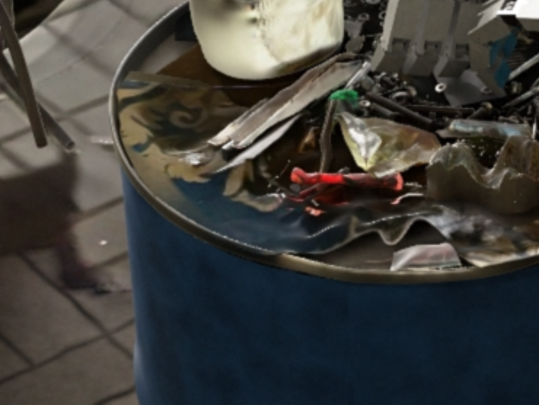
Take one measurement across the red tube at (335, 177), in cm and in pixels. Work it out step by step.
Physical span: about 10.4 cm
Edge pixels: (291, 176), (403, 180)
Apparent span = sqrt((403 - 291)^2 + (180 - 176)^2) = 112 px
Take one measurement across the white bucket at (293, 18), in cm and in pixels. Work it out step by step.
Physical span: about 15.0 cm
Edge pixels: (189, 0), (341, 0)
Apparent span = 341 - 189 = 152 px
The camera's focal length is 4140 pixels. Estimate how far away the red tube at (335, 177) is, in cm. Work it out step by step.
Distance = focal length * physical span / apparent span = 4140 * 10.4 / 112 = 384.4 cm
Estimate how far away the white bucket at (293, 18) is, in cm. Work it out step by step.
Distance = focal length * physical span / apparent span = 4140 * 15.0 / 152 = 408.6 cm
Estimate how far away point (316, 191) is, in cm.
387.5
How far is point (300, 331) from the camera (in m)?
3.825
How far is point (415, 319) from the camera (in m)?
3.789
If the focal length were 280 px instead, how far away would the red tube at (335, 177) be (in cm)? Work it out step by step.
Distance = focal length * physical span / apparent span = 280 * 10.4 / 112 = 26.0 cm
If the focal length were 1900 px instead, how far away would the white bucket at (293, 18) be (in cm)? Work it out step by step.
Distance = focal length * physical span / apparent span = 1900 * 15.0 / 152 = 187.5 cm
